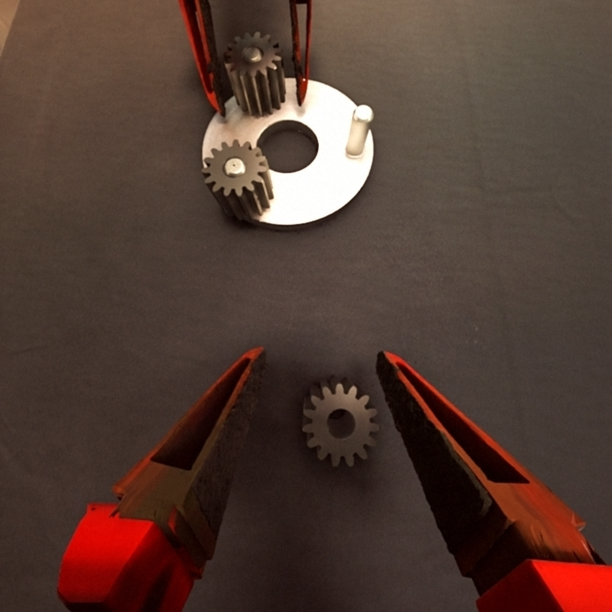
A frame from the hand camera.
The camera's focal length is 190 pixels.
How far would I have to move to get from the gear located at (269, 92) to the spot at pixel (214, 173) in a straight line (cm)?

Approximately 8.6 centimeters

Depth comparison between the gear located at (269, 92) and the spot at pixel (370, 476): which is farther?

The gear located at (269, 92)

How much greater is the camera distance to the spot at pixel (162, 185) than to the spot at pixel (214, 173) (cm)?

Approximately 3.7 centimeters

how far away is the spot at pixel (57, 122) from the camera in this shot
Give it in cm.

Approximately 16.9 centimeters

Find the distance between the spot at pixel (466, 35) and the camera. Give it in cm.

Approximately 18.1 centimeters

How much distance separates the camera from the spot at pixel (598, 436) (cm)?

Approximately 12.5 centimeters

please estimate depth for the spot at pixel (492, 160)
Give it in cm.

Approximately 15.9 centimeters

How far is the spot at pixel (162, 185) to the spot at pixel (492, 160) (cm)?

Approximately 27.5 centimeters

